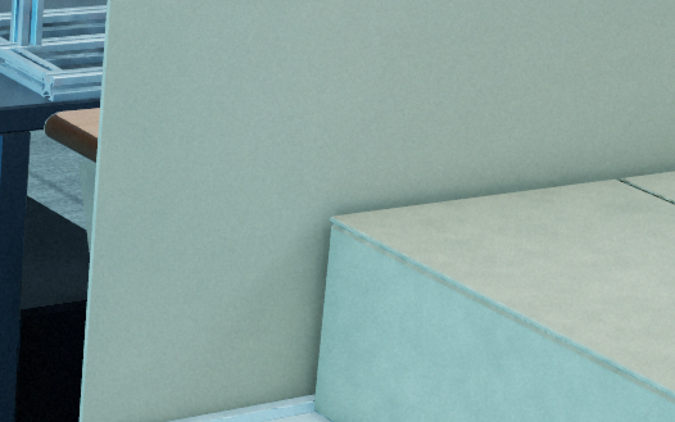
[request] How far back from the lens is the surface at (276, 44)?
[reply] I'd say 5.1 ft.
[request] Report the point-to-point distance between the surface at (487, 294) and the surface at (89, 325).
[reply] It comes to 0.8 ft.
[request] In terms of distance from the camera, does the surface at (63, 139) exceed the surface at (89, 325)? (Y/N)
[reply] Y
